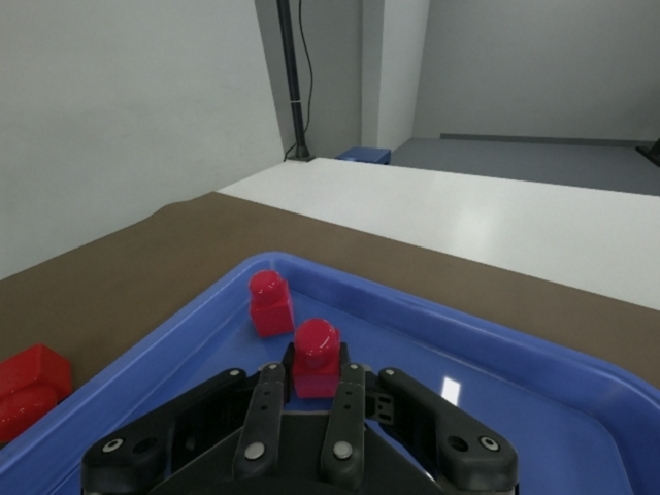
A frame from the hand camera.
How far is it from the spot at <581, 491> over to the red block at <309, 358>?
0.162 meters
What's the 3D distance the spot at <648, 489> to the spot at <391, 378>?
0.149 meters
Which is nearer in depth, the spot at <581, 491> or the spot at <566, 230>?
the spot at <581, 491>
